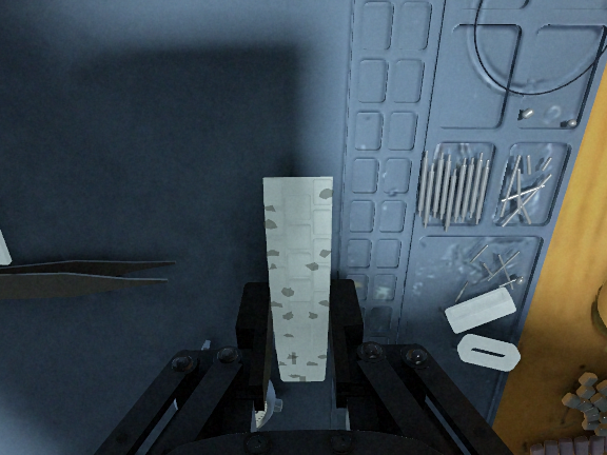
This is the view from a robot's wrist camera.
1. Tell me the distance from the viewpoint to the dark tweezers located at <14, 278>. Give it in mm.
about 144 millimetres
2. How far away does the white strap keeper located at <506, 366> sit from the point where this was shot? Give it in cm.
about 16.7 centimetres
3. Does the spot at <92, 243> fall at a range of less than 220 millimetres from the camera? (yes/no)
yes
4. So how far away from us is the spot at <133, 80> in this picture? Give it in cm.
about 12.2 centimetres
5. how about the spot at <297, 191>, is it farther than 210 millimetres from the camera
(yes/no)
no
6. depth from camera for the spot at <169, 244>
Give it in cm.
about 14.7 centimetres
